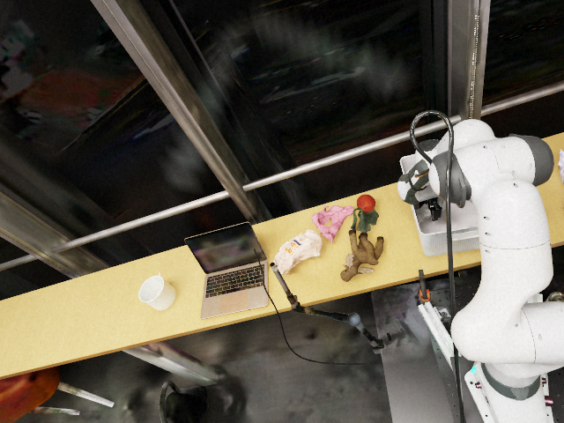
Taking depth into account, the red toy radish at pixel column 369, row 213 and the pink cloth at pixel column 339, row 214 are 0.13 m apart.
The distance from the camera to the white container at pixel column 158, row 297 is 1.49 m.
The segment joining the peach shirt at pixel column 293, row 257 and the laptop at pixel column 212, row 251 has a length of 0.37 m.
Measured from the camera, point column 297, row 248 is 1.39 m away.
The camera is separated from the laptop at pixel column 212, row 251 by 1.52 m.
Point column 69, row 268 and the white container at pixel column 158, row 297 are 0.75 m apart.
